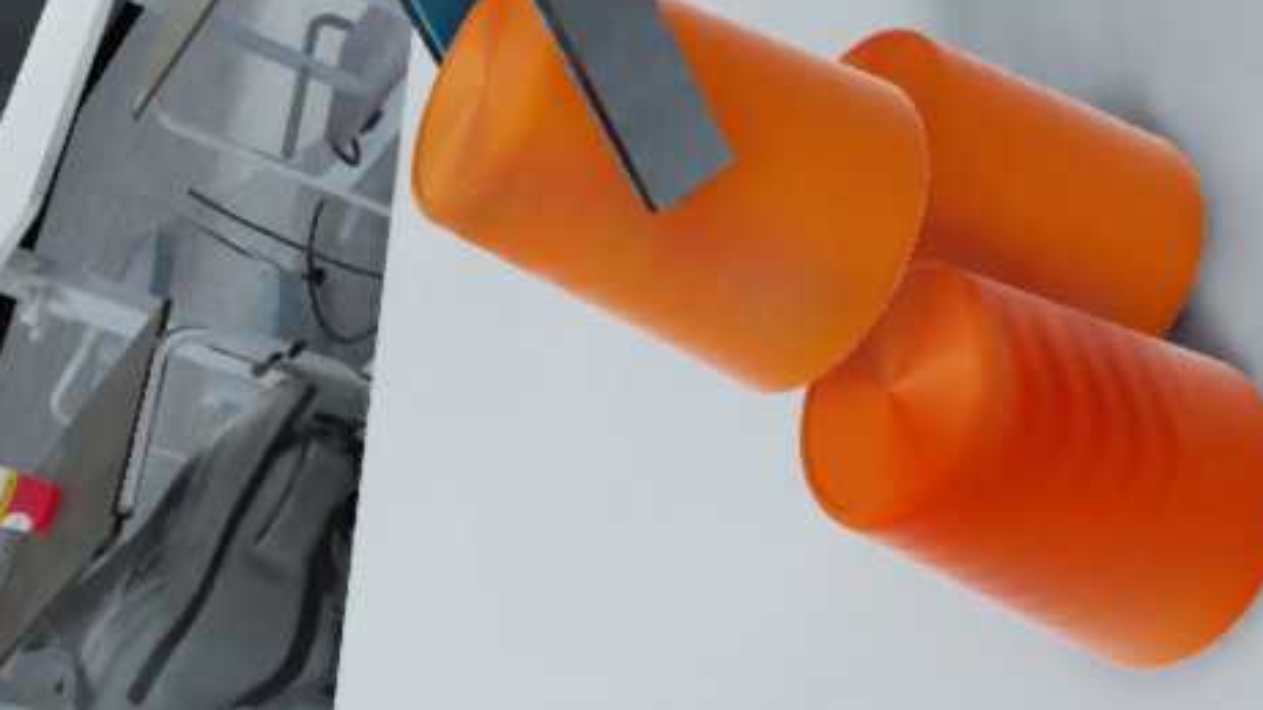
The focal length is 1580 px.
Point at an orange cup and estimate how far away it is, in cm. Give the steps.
Position in the image: (1108, 519)
Edge pixels: (979, 596), (1116, 323)
Size in the image = sqrt((1116 - 979)**2 + (596 - 323)**2) = 305 px
True size ~ 6.0 cm
Depth = focal length * true size / size in the image = 1580 * 6.0 / 305 = 31.1 cm
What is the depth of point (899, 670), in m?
0.386
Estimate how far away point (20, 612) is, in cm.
152.3
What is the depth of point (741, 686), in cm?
43.5
